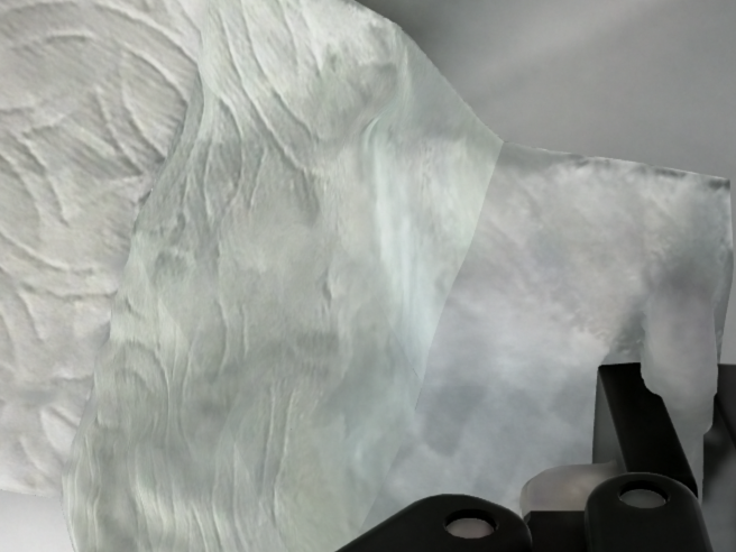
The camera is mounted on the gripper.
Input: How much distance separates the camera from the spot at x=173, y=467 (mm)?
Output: It's 212 millimeters away.
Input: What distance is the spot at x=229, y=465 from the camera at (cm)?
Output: That's 19.8 centimeters.
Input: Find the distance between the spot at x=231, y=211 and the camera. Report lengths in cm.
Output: The camera is 21.5 centimeters from the spot at x=231, y=211.
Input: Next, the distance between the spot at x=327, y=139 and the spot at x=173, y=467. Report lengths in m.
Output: ~0.062 meters
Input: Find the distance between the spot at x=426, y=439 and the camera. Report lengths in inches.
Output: Depth: 6.5 inches.
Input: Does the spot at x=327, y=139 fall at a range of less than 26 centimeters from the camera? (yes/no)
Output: Yes
